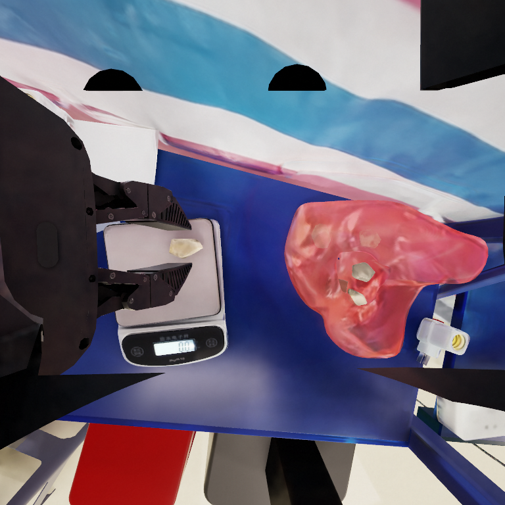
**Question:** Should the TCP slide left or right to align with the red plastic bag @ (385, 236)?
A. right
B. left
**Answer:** A. right

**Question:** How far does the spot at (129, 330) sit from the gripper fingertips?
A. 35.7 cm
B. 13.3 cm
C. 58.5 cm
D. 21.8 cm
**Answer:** B. 13.3 cm

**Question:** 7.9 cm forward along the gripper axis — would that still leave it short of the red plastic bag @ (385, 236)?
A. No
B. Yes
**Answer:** A. No

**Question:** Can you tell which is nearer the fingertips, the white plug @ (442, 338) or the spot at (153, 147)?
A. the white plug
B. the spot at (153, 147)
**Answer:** B. the spot at (153, 147)

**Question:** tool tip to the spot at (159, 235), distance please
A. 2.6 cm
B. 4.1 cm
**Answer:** B. 4.1 cm

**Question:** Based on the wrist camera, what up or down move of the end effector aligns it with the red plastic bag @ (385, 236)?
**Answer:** up: 1.4 cm

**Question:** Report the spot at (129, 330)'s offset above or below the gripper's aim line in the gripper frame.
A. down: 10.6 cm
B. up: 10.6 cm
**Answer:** A. down: 10.6 cm

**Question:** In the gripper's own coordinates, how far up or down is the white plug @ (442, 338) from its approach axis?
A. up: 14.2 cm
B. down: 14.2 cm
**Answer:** B. down: 14.2 cm

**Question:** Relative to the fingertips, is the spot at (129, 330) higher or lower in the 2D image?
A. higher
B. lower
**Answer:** B. lower

